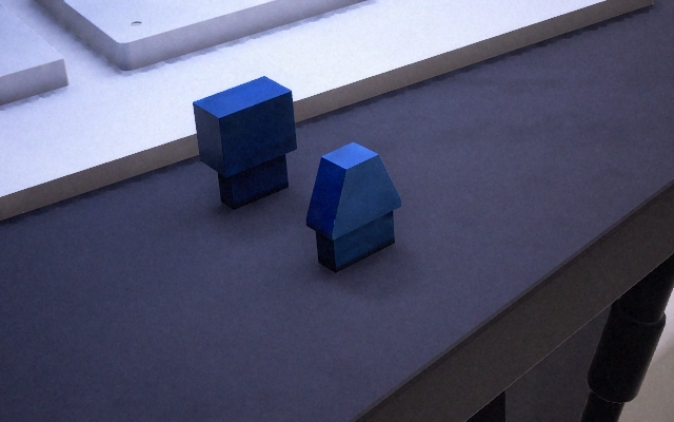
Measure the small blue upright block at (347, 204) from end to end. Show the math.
True size: about 2.2 cm
Opposite edges: (307, 225), (392, 182)
Size in the image = sqrt((392 - 307)^2 + (225 - 182)^2) = 95 px
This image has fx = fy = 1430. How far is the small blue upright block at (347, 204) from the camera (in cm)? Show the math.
Distance = focal length * true size / size in the image = 1430 * 2.2 / 95 = 33.1 cm
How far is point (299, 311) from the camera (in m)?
0.312
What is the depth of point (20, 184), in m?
0.359
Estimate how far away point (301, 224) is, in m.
0.345
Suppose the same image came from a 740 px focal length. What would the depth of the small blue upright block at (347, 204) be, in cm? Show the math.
Distance = focal length * true size / size in the image = 740 * 2.2 / 95 = 17.1 cm
